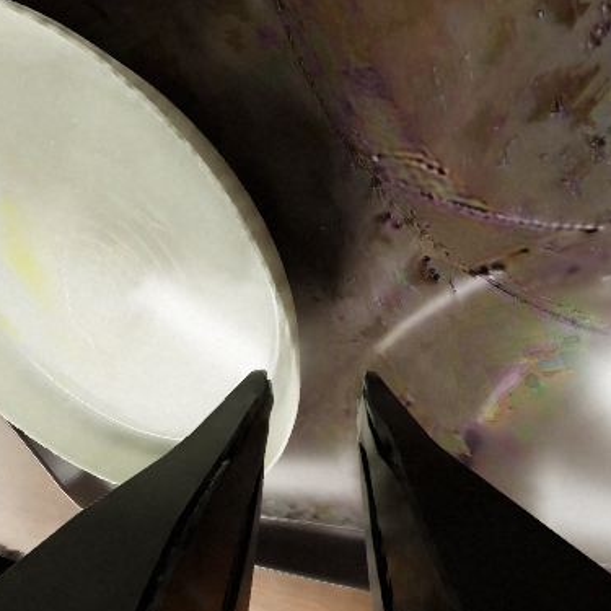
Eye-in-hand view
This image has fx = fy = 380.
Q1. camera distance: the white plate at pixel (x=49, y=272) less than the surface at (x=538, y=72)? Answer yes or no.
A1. No

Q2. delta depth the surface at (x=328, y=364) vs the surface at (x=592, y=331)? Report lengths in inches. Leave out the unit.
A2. 1.6

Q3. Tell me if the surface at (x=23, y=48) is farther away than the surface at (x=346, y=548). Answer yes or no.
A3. No

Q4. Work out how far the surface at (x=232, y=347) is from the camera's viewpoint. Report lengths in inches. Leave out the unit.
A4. 5.6

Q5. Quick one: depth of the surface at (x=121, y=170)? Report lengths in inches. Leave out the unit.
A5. 4.7

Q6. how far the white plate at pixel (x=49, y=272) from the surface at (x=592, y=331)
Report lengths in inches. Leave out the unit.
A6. 7.4

